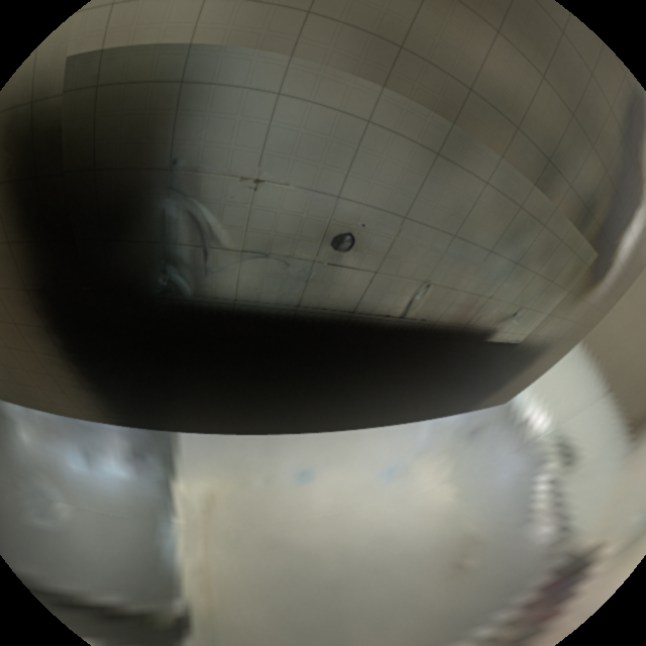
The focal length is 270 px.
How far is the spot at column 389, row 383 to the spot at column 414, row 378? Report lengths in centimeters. approx. 12.3 cm
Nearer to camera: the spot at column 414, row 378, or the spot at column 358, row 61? the spot at column 358, row 61
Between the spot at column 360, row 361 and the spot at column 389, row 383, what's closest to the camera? the spot at column 360, row 361
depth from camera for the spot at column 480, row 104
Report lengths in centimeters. approx. 34.7 cm
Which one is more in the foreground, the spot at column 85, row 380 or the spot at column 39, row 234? the spot at column 39, row 234
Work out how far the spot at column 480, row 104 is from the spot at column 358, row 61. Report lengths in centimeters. approx. 25.6 cm
